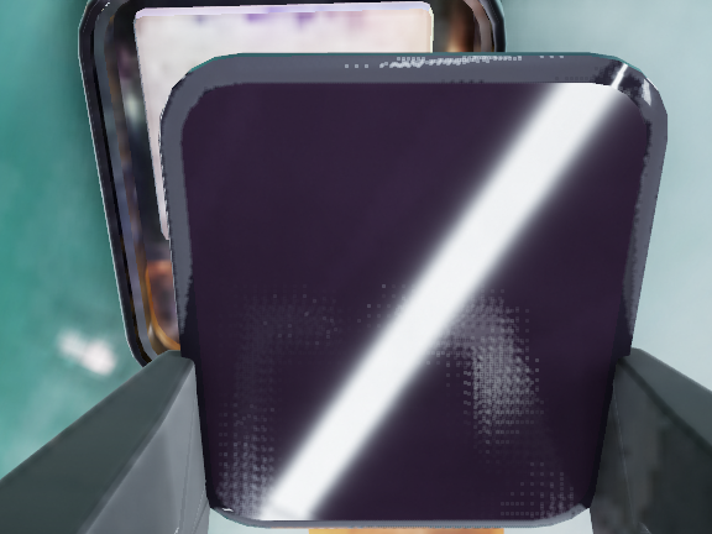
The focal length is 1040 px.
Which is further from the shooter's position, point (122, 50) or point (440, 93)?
point (122, 50)

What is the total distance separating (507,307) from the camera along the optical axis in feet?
0.25

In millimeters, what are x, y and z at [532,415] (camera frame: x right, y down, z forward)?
(14, 12, 82)

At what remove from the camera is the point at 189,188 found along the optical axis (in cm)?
7.1

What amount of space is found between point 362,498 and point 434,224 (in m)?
0.03

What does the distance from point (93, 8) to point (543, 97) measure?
0.134ft

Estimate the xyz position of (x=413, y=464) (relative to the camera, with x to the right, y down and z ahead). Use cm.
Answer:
(0.5, 1.6, 8.5)

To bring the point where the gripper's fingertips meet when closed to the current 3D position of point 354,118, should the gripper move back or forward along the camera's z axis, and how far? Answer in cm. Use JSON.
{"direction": "back", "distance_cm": 1.9}

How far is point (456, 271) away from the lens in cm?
7.5

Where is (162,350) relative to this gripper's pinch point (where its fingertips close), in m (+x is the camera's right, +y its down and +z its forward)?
(-0.024, -0.003, 0.022)

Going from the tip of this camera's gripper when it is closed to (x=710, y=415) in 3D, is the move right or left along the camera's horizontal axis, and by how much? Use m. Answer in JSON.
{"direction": "right", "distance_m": 0.019}

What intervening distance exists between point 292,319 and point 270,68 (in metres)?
0.02

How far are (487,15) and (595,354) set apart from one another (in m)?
0.03

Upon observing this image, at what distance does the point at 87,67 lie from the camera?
90 millimetres

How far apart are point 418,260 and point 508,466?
2.1 cm

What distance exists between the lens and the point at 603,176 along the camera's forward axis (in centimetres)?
7.1

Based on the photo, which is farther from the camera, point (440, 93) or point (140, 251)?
point (140, 251)

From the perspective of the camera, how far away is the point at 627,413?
7.7cm

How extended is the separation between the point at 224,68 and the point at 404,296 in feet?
0.07

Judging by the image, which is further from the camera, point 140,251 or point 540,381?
point 140,251

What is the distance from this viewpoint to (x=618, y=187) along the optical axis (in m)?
0.07

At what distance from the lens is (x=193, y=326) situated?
0.08 meters

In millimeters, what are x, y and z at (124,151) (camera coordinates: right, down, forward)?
(-22, -11, 98)

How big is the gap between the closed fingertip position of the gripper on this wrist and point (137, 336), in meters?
0.03

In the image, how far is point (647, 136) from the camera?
7.0cm
